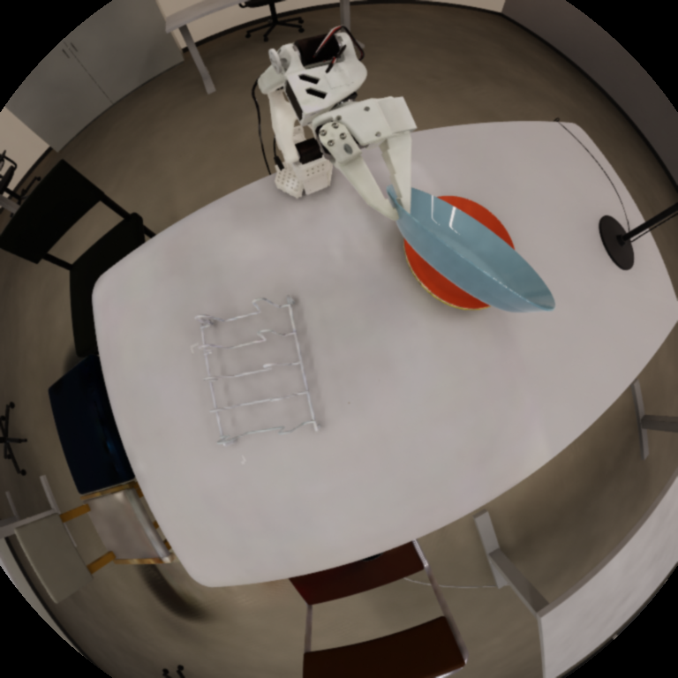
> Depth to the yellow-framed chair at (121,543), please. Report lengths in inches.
25.0
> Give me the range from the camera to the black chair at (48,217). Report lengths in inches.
19.8
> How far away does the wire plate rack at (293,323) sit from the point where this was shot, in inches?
15.2
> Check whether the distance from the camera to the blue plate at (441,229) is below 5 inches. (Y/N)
N
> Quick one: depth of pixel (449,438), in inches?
15.7
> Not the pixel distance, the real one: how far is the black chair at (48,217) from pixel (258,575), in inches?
45.9
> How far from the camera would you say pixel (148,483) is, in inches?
15.8
